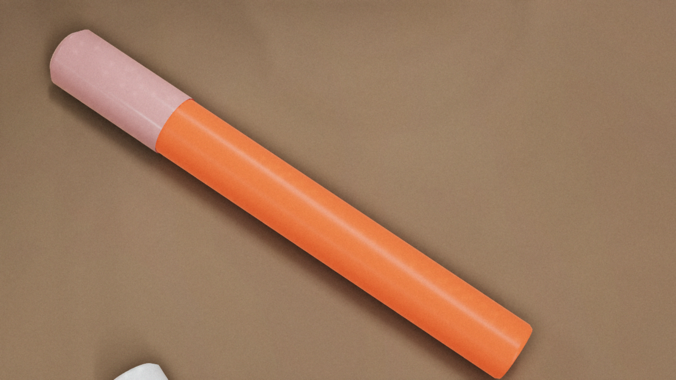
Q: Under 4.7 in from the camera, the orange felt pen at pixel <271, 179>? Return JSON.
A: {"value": false}
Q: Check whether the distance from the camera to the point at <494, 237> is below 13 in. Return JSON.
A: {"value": true}
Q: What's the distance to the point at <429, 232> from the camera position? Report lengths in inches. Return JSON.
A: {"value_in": 9.5}
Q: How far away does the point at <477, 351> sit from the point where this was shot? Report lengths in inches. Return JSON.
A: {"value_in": 8.7}
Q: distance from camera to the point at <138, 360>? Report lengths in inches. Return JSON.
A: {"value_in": 8.6}
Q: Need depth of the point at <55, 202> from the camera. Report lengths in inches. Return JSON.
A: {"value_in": 9.1}
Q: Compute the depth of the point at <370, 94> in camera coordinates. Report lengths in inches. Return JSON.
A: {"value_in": 10.1}
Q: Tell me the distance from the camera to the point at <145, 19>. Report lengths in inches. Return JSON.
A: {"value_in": 10.1}
